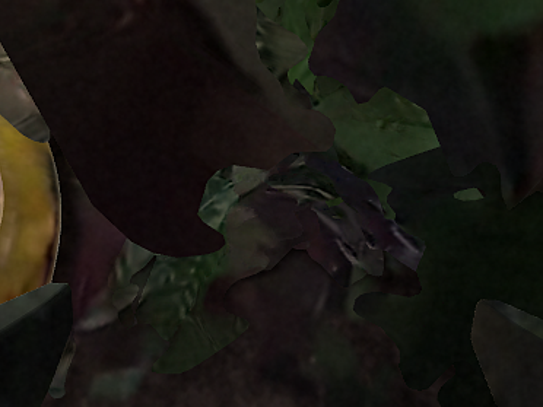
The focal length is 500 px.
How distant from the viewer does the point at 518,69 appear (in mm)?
174

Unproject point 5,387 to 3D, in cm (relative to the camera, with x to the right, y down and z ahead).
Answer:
(-4.3, 3.0, 8.1)

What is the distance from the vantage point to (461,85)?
17.9cm

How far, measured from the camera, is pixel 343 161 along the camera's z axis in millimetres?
338

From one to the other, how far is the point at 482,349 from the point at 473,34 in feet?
0.350

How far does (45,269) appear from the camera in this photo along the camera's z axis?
0.398 m

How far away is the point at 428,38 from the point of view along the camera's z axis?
16.7 cm

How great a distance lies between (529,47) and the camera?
0.554 feet

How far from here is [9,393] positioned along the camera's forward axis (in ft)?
0.272

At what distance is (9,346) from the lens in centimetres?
8.1

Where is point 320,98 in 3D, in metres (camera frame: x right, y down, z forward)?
(0.034, -0.076, 0.353)

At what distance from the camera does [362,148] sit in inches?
13.46

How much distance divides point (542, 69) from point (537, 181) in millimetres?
53

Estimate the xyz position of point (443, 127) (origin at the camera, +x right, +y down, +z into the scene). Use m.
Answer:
(0.065, -0.029, 0.191)
